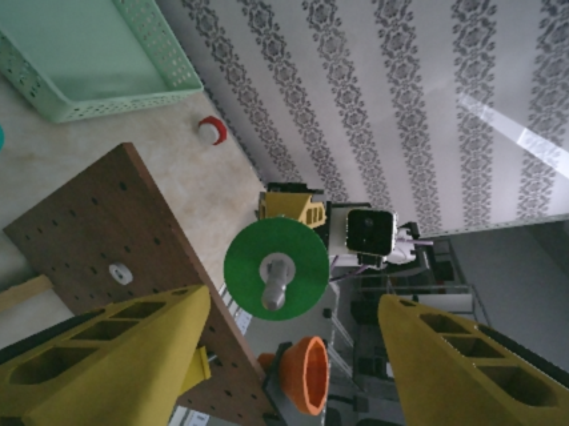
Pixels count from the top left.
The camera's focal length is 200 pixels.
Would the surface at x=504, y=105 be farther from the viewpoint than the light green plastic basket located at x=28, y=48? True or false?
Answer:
true
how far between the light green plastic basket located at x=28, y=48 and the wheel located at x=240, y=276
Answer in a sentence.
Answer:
The light green plastic basket located at x=28, y=48 and the wheel located at x=240, y=276 sit about 0.470m from each other.
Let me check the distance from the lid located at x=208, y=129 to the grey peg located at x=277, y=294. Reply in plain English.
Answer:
Straight-line distance, the lid located at x=208, y=129 to the grey peg located at x=277, y=294: 0.517m.
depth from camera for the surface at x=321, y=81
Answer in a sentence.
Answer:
In this image, the depth of the surface at x=321, y=81 is roughly 0.522m.
